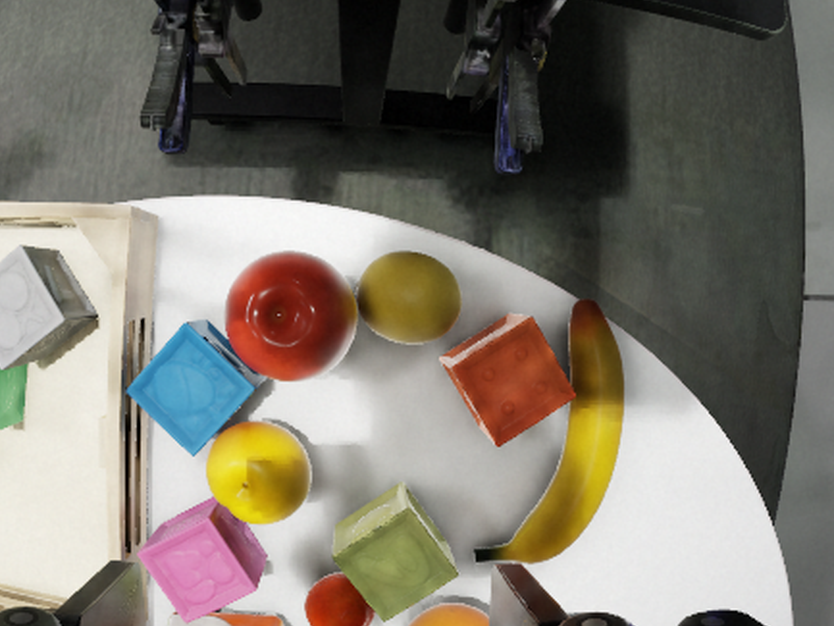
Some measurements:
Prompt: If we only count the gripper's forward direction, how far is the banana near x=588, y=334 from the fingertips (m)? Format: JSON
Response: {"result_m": 0.223}

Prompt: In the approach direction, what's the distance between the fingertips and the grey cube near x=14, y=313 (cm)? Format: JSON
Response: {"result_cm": 20.1}

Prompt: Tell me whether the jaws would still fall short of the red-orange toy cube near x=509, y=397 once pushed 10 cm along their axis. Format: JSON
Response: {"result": true}

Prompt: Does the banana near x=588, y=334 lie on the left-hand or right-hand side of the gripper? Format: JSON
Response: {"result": "right"}

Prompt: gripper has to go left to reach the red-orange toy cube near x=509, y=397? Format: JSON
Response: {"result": false}

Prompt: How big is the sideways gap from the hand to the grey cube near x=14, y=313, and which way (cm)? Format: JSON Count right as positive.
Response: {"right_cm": -18.5}

